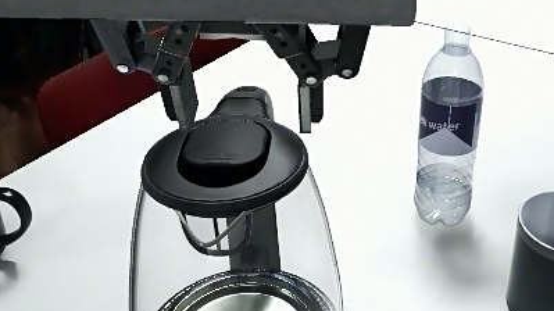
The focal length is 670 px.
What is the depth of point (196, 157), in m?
0.44
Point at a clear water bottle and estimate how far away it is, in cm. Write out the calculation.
Pixel: (436, 138)
Endpoints: (441, 221), (458, 22)
Size in the image = sqrt((458 - 441)**2 + (221 - 22)**2) = 200 px
Actual size ~ 21.3 cm
Distance = focal length * actual size / size in the image = 670 * 21.3 / 200 = 71.4 cm
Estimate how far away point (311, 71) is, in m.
0.33
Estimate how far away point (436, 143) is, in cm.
67.1
